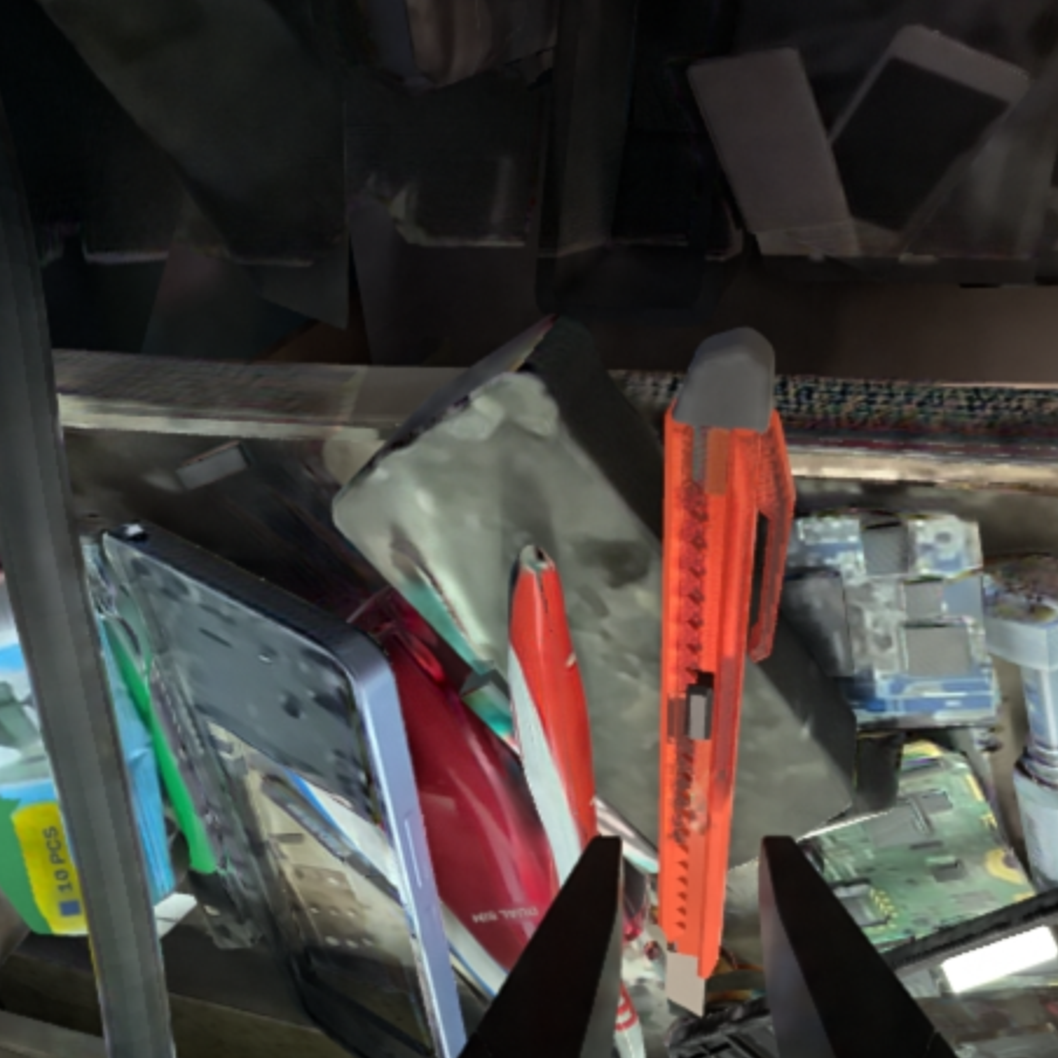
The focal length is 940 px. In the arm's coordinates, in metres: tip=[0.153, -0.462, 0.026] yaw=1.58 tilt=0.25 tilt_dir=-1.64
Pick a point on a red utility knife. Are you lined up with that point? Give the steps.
Red utility knife: pixel (726, 476)
Spot straight below the gripper: (723, 725)
Error right in the picture ≈ -0.003 m
Error up in the picture ≈ 0.044 m
Picture right, in the arm's axes = (cos(yaw), sin(yaw)) = (cos(1.58), sin(1.58)) = (-0.009, 1.000)
Picture up, in the arm's axes = (-sin(yaw), cos(yaw)) = (-1.000, -0.009)
Move = error right × picture right + error up × picture up = -0.003 × (-0.009, 1.000) + 0.044 × (-1.000, -0.009) = (-0.044, -0.003) m
New position = tip + move = (0.153, -0.462) + (-0.044, -0.003) = (0.109, -0.465) m
Length of the move = √((-0.044)² + (-0.003)²) = 0.044 m
Lined up (within 0.02 m)? 0.044 ≥ 0.02, so no
